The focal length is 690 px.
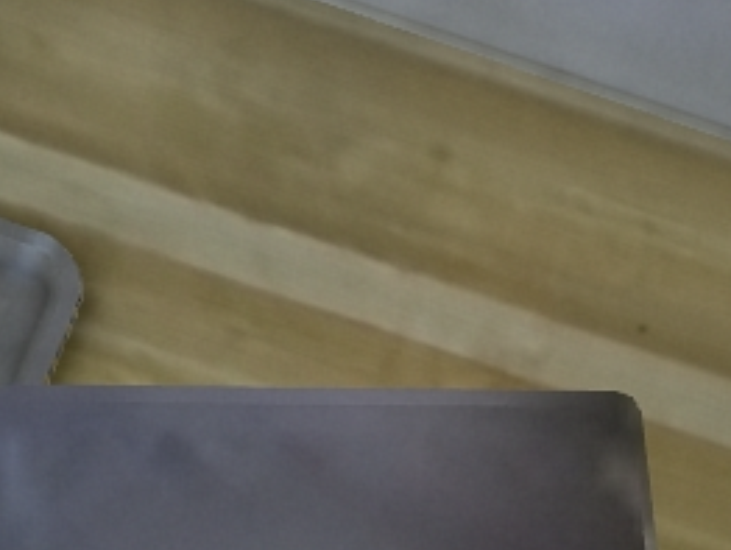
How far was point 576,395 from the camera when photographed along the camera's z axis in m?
0.080

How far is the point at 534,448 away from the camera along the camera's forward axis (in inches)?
2.96

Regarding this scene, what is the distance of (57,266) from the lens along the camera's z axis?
399mm

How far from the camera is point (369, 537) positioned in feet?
0.230

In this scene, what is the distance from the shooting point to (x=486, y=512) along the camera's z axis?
72mm

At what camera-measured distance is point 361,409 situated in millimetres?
76

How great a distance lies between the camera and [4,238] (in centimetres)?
39.9

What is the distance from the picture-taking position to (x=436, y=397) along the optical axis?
7.8 centimetres
